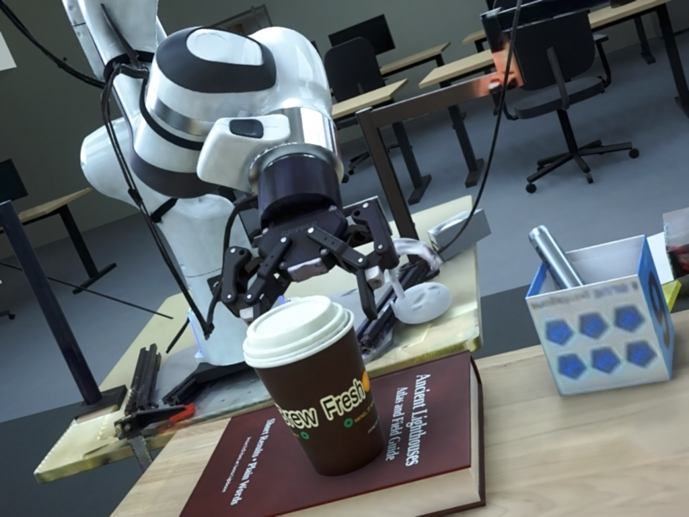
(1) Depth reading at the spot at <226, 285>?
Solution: around 73.1 cm
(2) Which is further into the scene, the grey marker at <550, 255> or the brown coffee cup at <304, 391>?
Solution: the grey marker
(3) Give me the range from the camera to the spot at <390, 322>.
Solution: around 128.2 cm
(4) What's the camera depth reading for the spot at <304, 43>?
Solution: around 85.4 cm
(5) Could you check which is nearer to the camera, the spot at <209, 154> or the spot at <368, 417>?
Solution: the spot at <368, 417>
